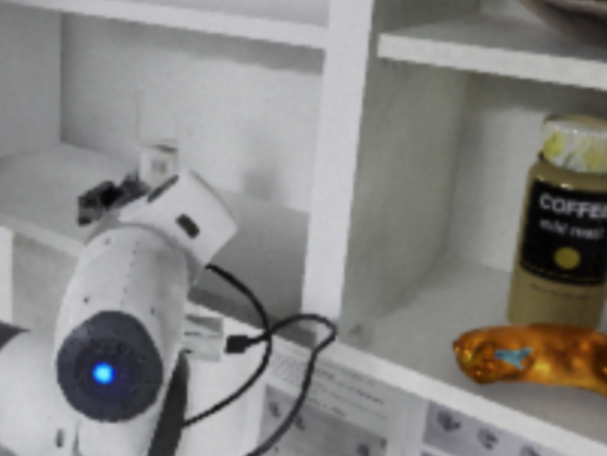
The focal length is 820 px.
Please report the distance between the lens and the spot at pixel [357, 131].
26.4 in
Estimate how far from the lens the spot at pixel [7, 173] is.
41.1 in
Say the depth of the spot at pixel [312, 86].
38.4 in
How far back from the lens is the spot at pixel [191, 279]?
25.6 in
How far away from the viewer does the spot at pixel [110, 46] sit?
43.5 in
